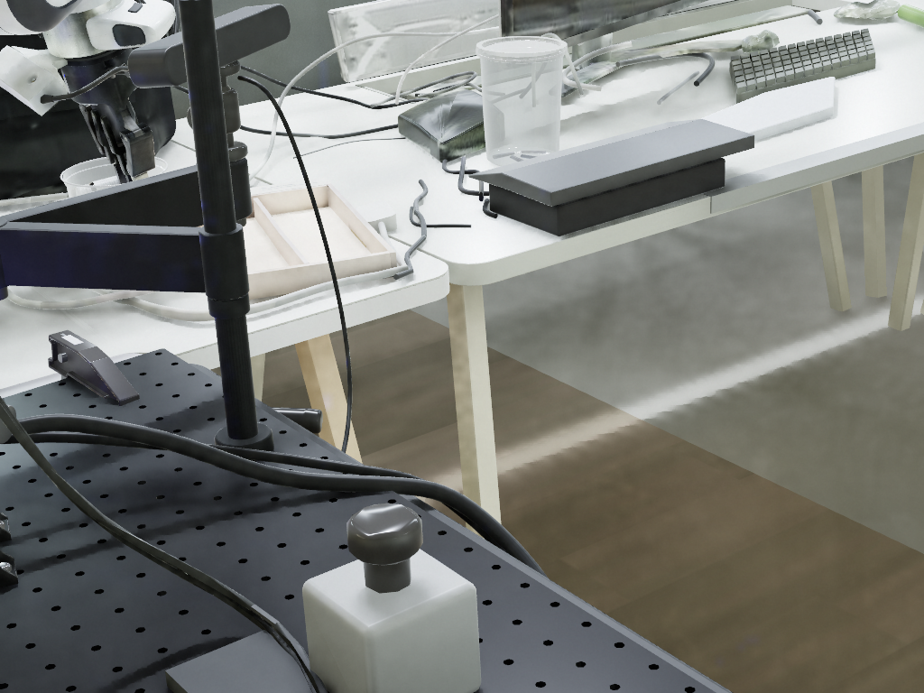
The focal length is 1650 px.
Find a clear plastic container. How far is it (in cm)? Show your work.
Position in the image: (524, 124)
Edges: (482, 112), (560, 108)
Size in pixels = sqrt((560 - 482)^2 + (112 - 108)^2) = 78 px
Actual size ≈ 9.3 cm
Depth = focal length * actual size / size in pixels = 1650 * 9.3 / 78 = 196.7 cm
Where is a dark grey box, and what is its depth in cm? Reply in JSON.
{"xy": [680, 185], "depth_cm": 184.5}
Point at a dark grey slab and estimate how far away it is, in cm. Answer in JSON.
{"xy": [578, 181], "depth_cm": 176.7}
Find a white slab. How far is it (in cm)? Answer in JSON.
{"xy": [762, 109], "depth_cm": 213.6}
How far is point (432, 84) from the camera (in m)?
2.338
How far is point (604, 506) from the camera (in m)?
2.698
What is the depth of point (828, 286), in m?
3.418
